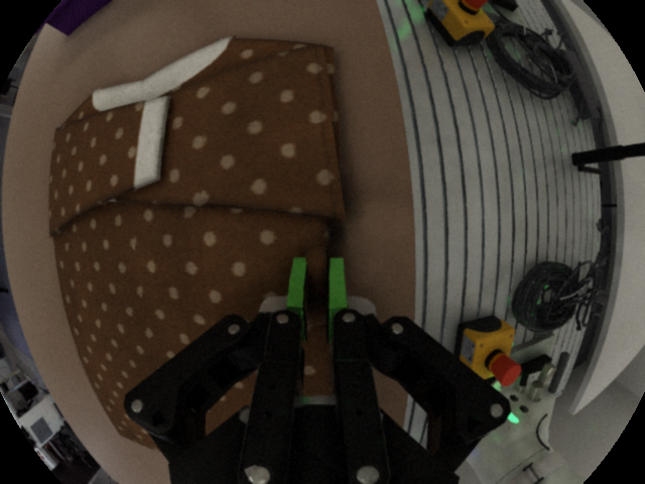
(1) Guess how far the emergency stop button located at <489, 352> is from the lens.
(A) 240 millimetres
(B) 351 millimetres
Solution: (A)
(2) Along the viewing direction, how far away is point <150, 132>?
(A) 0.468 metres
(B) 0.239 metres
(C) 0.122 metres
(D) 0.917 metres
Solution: (C)
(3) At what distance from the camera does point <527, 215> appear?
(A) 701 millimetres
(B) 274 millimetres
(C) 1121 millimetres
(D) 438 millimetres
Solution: (B)
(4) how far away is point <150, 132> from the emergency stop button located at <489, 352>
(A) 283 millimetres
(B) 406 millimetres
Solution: (B)
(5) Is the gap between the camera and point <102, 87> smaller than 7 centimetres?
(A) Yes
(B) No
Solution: (B)
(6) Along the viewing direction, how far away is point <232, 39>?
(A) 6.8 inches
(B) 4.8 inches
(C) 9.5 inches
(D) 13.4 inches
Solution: (B)
